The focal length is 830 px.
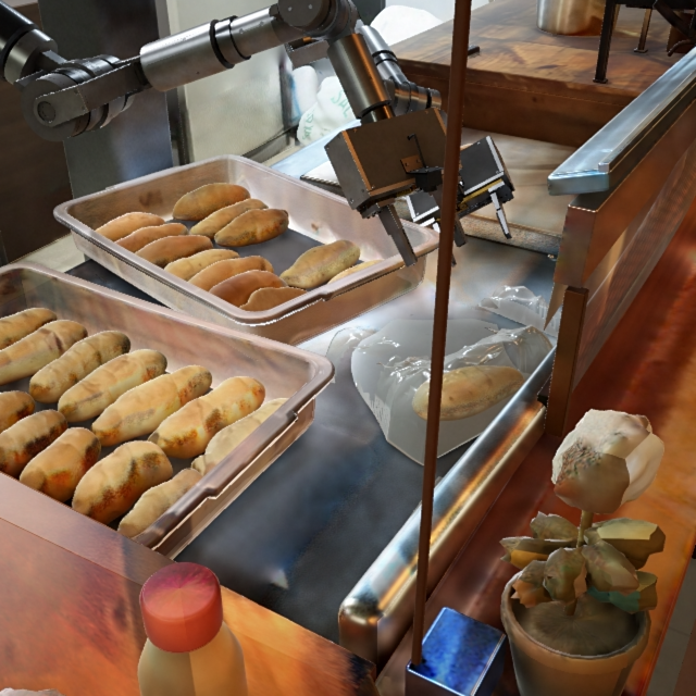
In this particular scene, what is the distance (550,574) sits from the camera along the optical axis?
429 mm

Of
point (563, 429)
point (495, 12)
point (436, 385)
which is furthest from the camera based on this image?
point (495, 12)

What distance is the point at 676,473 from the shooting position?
66.0 cm

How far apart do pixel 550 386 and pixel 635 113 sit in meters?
0.243

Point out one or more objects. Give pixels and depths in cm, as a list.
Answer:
- black gas burner (668, 8): 150.2 cm
- brown bread roll (260, 224): 131.1 cm
- potted plant (603, 606): 48.0 cm

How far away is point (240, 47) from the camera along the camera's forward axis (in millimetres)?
991

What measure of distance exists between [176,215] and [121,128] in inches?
7.15

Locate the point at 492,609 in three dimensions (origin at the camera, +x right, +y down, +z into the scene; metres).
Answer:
(0.095, 0.172, 0.548)

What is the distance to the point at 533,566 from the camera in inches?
17.81

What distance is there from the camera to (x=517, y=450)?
0.653 meters

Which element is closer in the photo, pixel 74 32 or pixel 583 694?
pixel 583 694

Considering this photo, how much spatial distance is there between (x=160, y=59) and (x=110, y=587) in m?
0.696

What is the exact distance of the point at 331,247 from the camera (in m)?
1.231

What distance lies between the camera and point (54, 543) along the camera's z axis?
0.589 meters

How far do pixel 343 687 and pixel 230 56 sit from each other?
29.96 inches

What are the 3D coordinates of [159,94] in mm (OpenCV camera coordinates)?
(-331, -445, 1461)

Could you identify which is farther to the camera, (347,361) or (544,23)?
(544,23)

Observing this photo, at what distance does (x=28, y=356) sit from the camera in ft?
3.283
